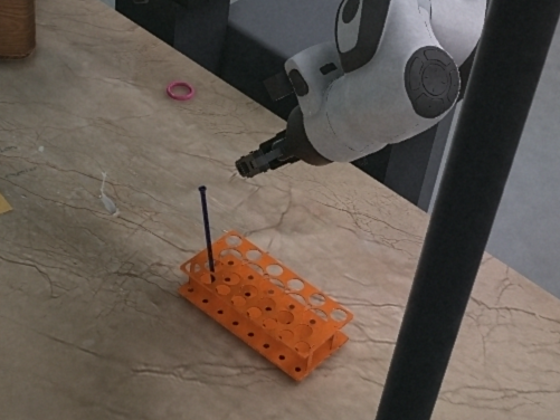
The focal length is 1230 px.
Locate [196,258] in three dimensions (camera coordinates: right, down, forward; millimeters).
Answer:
(-105, 61, 1572)

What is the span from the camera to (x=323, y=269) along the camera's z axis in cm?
165.8

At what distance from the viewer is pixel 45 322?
1.538 metres

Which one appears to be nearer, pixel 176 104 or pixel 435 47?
pixel 435 47

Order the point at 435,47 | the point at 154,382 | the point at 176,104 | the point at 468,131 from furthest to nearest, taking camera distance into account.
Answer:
the point at 176,104
the point at 154,382
the point at 435,47
the point at 468,131

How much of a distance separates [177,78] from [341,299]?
503mm

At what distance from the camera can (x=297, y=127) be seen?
53.29 inches

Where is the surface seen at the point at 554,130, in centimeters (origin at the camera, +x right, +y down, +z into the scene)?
(72.1, -21.0, 318.8)

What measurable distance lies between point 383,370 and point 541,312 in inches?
10.02

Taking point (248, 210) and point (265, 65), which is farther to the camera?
point (265, 65)

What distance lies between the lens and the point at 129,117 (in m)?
1.842

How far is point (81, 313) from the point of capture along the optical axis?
1.555 metres

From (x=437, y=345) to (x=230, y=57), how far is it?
193.9 centimetres

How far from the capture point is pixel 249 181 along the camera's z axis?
177.1cm

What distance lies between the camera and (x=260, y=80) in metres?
2.229

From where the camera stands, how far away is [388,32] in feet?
4.056

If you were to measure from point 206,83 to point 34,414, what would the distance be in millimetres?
672
